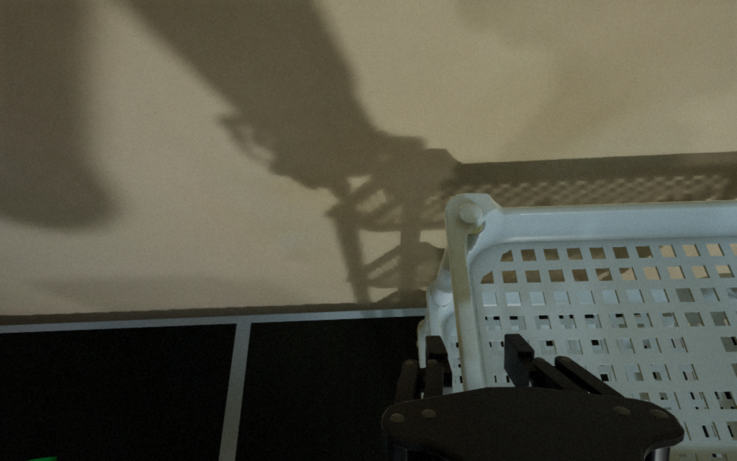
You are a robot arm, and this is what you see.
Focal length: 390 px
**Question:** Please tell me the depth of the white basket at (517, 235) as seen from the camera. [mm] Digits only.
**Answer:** 244

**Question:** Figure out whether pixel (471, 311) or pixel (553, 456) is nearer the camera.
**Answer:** pixel (553, 456)

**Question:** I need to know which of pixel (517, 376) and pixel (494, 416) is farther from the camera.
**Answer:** pixel (517, 376)

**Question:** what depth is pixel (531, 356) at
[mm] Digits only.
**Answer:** 170

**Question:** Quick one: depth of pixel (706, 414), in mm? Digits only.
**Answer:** 197

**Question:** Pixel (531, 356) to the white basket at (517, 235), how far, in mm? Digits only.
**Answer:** 94

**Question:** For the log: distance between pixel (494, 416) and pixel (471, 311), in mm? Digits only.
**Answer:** 73

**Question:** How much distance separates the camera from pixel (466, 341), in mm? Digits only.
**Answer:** 183

